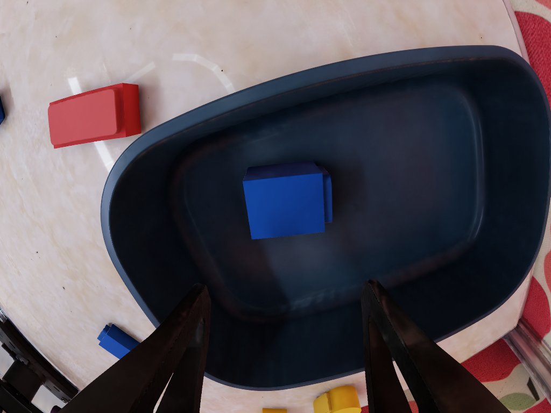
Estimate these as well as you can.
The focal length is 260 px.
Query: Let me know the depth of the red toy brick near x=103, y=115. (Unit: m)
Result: ~0.118 metres.
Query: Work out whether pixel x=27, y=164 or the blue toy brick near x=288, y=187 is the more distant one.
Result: Pixel x=27, y=164.
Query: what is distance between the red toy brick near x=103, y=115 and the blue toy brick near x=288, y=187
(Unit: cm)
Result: ~11.2 centimetres.
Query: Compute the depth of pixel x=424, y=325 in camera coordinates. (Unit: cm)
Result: ~14.1 centimetres.
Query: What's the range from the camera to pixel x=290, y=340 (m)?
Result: ~0.170 metres.
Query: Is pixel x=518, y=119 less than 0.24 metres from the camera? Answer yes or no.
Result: Yes.
